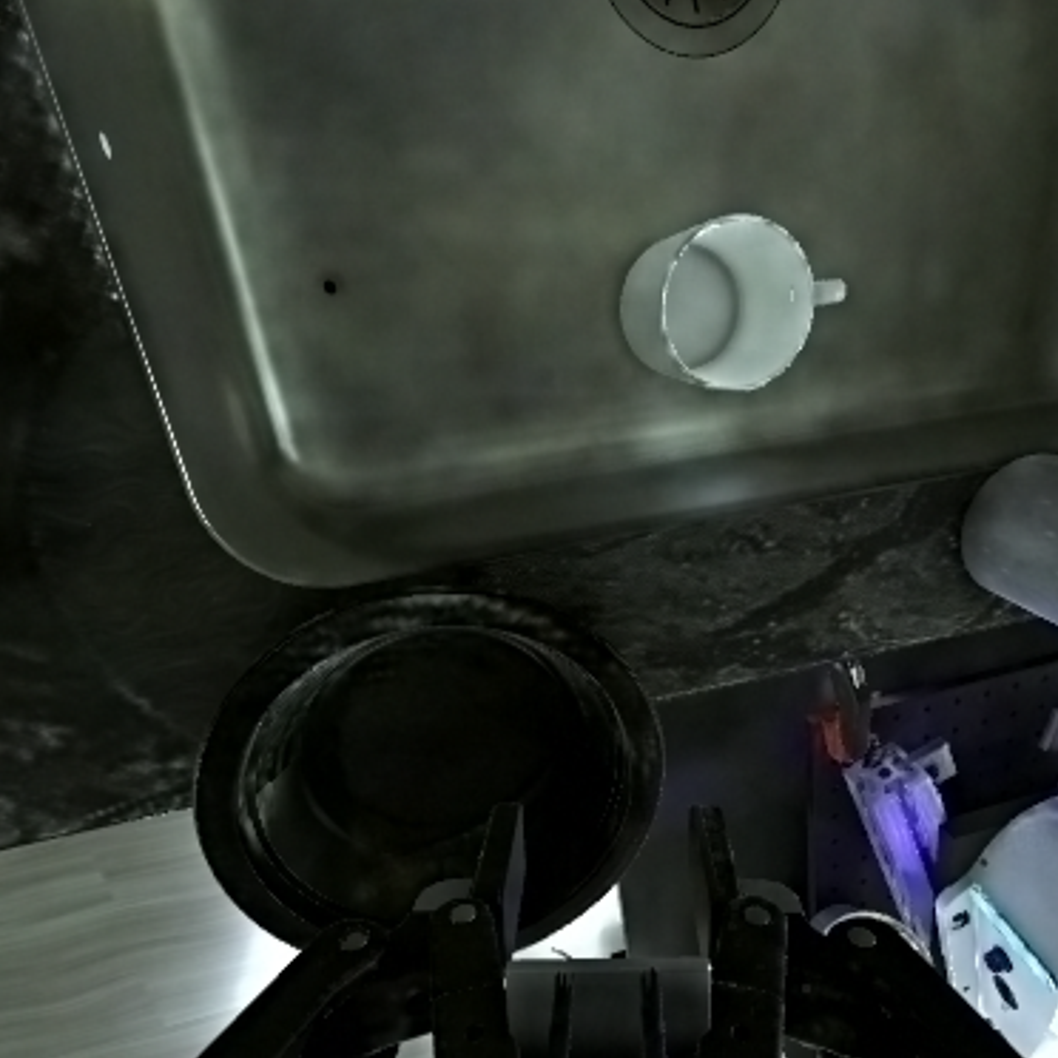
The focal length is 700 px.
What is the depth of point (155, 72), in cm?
30.0
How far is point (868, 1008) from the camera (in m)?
0.12
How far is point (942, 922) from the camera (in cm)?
51.1
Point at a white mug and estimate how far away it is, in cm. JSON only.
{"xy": [735, 317], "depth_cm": 41.3}
